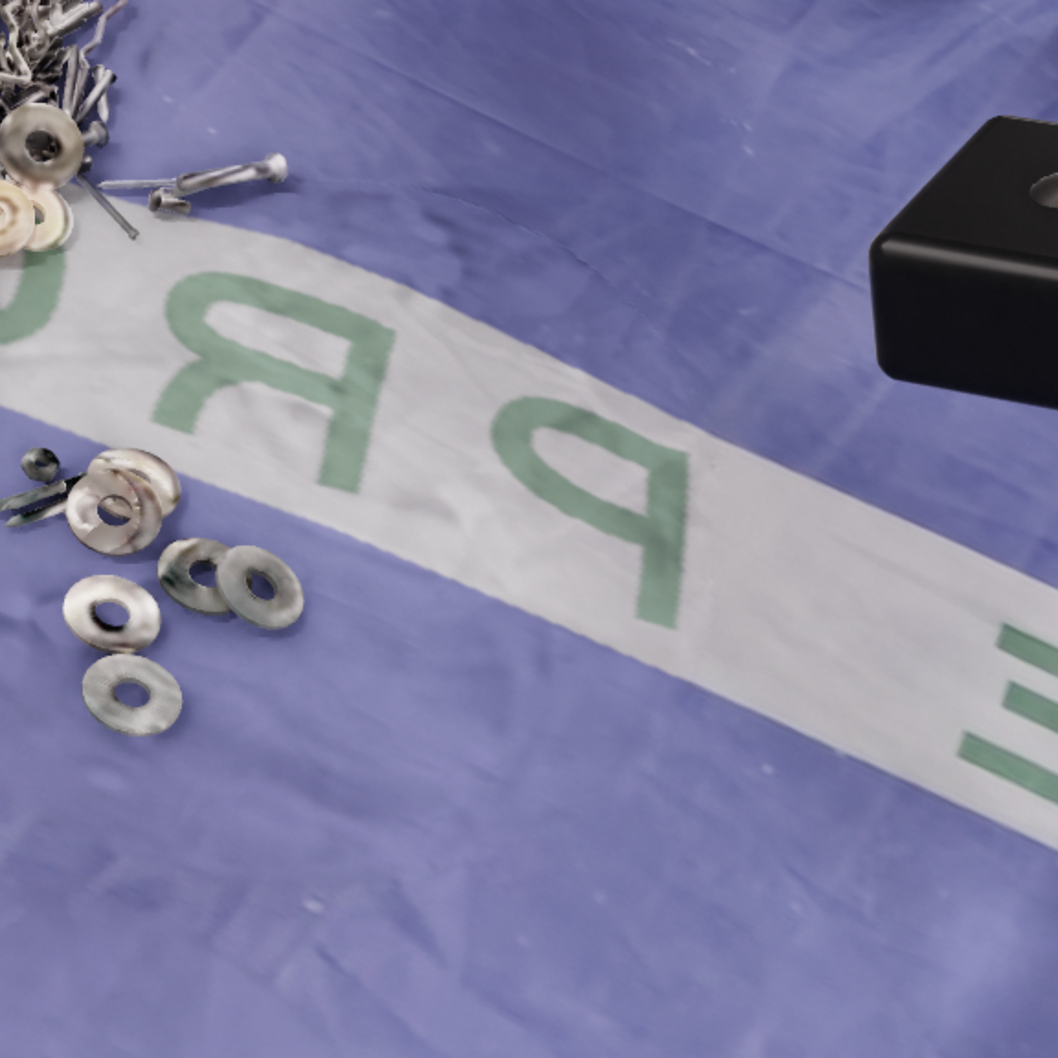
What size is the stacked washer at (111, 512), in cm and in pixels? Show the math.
True size ≈ 1.7 cm
Edges: (66, 512), (163, 512)
Size in pixels = 163 - 66 = 97 px
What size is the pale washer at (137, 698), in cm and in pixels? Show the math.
True size ≈ 1.7 cm
Edges: (86, 672), (176, 718)
Size in pixels = √((176 - 86)² + (718 - 672)²) = 101 px
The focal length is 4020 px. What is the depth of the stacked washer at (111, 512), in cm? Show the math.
Depth = focal length · true size / size in pixels = 4020 · 1.7 / 97 = 70.5 cm
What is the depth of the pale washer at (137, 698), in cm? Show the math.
Depth = focal length · true size / size in pixels = 4020 · 1.7 / 101 = 67.7 cm
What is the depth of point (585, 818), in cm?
67.1
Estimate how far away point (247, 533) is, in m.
0.694
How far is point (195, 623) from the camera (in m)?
0.677
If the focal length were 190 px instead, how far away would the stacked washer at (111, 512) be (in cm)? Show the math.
Depth = focal length · true size / size in pixels = 190 · 1.7 / 97 = 3.3 cm
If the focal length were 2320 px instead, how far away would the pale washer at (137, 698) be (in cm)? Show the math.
Depth = focal length · true size / size in pixels = 2320 · 1.7 / 101 = 39.0 cm
